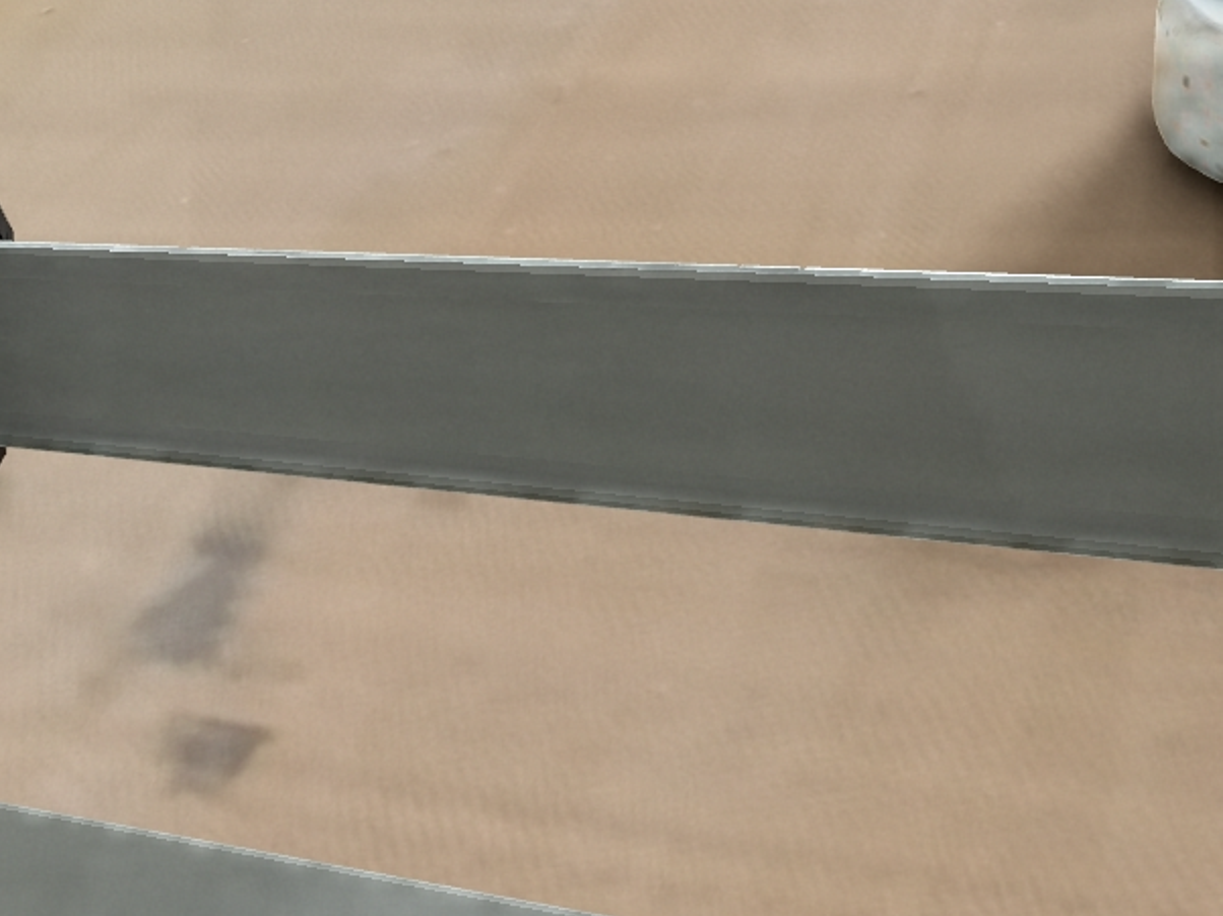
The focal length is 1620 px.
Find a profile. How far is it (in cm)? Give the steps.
Location: (710, 380)
Opposite edges: (439, 491), (448, 255)
Size in pixels = √((448 − 439)² + (491 − 255)²) = 236 px
Real size ≈ 2.0 cm
Distance = focal length × real size ÷ size in pixels = 1620 × 2.0 ÷ 236 = 13.7 cm
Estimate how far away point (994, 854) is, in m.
0.247
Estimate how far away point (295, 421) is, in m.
0.144
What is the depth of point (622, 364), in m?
0.131
